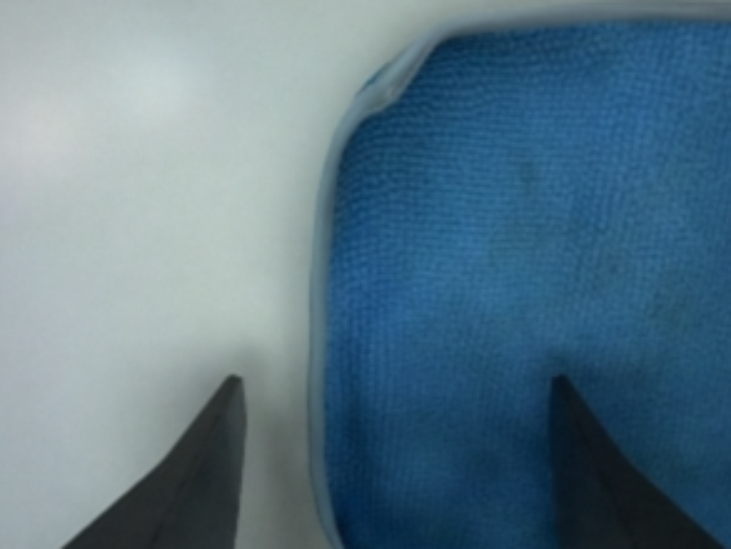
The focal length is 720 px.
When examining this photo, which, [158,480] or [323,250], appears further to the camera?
[323,250]

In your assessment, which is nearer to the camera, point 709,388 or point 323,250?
point 323,250

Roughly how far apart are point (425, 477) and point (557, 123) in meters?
0.086

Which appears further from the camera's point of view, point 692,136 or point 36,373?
point 36,373

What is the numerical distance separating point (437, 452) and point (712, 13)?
0.108 metres

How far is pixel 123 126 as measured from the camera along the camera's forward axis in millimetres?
143

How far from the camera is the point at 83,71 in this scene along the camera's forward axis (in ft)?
0.455

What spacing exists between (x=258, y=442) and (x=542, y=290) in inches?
2.93

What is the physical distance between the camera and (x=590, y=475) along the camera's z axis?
0.377ft

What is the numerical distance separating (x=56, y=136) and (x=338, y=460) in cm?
8.8

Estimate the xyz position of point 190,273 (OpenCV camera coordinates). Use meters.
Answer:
(-0.036, 0.000, 0.154)

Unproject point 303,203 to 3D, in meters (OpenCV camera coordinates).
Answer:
(-0.013, -0.015, 0.149)

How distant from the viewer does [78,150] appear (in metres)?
0.144

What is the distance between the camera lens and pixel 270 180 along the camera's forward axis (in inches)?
5.79

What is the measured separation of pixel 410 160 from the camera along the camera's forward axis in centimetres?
13.8

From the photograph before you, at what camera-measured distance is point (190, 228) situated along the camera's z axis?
0.150m

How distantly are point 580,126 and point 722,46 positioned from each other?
0.094 feet

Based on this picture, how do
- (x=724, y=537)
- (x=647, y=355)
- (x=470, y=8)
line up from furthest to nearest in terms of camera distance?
(x=724, y=537), (x=647, y=355), (x=470, y=8)

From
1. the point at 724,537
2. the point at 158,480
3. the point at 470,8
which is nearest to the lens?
the point at 158,480

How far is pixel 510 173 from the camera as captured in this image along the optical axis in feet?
0.471

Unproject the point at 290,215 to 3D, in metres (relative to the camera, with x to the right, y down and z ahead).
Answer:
(-0.015, -0.012, 0.150)

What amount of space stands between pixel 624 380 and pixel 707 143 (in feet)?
0.178

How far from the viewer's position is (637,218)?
140mm
